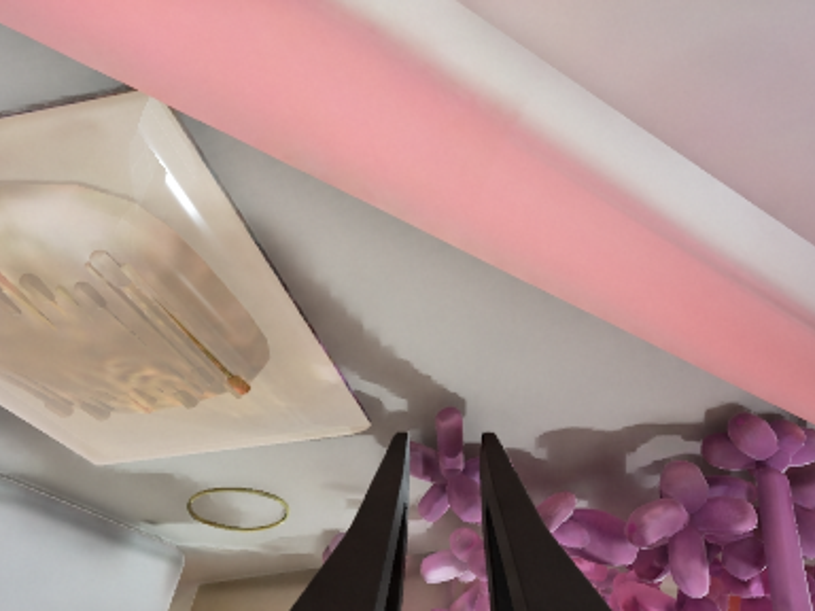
Q: Quick one: fingertip distance to the spot at pixel <75, 548>?
A: about 15.0 centimeters
Q: How far do I need to slide sideways to line up with the spot at pixel <461, 584>?
A: 0.9 centimeters to the right
Q: what is distance of the spot at pixel <461, 584> to the camera
A: about 20.4 centimeters
